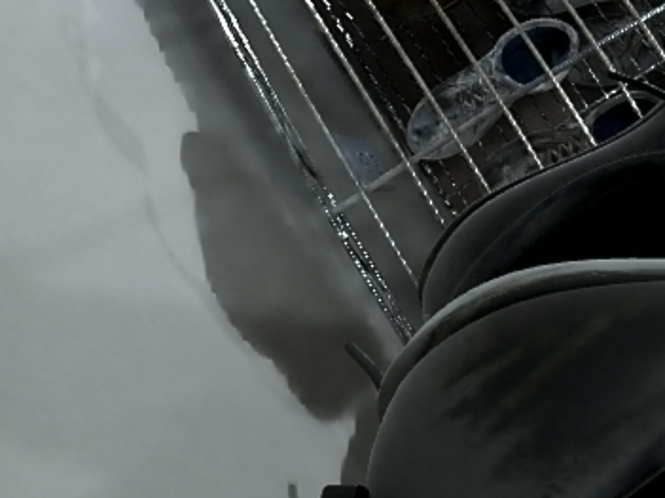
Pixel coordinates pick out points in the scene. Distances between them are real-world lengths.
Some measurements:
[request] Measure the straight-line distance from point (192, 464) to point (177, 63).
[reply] The estimated distance from point (177, 63) to point (192, 464) is 0.274 metres.
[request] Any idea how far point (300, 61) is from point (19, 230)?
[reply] From point (300, 61) to point (19, 230) it is 0.524 metres.
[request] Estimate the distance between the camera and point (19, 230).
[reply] In this image, the depth of point (19, 230) is roughly 0.172 metres.
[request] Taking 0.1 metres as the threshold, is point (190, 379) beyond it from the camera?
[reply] yes
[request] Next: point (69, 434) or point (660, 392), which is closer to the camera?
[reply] Of point (660, 392) and point (69, 434), the one nearer the lens is point (660, 392).
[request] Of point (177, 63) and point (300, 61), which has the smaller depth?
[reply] Between point (177, 63) and point (300, 61), the one more in the foreground is point (177, 63).
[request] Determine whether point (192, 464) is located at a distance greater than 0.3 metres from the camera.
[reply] no
